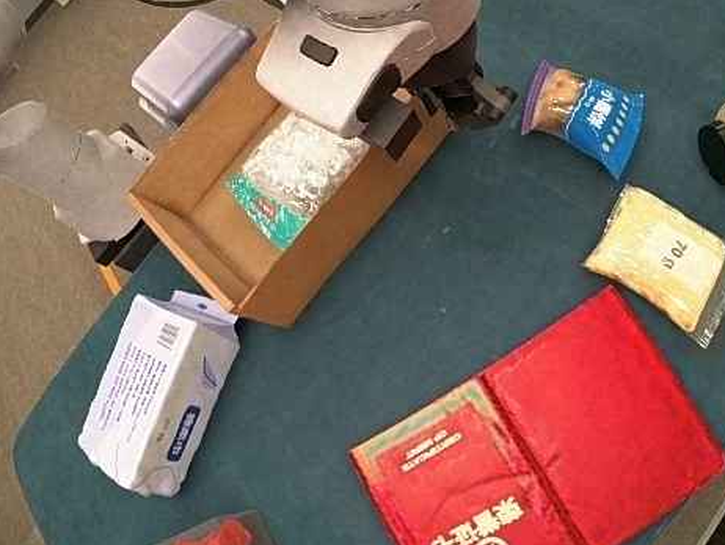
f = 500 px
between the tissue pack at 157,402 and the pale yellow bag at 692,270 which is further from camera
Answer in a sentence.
The tissue pack is further away.
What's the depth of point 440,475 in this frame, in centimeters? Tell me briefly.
About 46.1 centimeters.
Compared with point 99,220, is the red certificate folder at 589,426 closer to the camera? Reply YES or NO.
YES
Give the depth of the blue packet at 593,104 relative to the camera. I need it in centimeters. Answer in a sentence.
That's 47.4 centimeters.
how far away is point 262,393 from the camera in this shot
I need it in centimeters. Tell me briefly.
Estimated at 56.0 centimeters.
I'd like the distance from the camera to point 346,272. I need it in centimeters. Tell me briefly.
Close to 57.3 centimeters.
